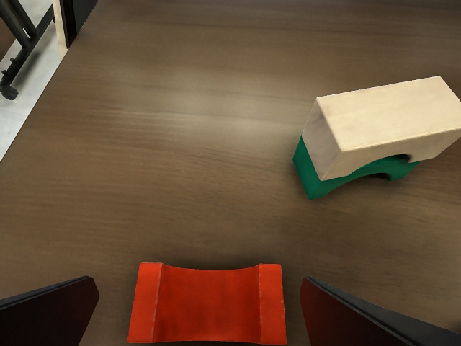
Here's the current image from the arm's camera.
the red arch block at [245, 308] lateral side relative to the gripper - Right
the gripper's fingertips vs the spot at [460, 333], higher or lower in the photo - Higher
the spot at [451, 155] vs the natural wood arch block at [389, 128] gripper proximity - The natural wood arch block at [389, 128]
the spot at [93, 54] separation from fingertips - 21 centimetres
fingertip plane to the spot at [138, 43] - 19 centimetres
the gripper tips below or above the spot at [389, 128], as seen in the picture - Below
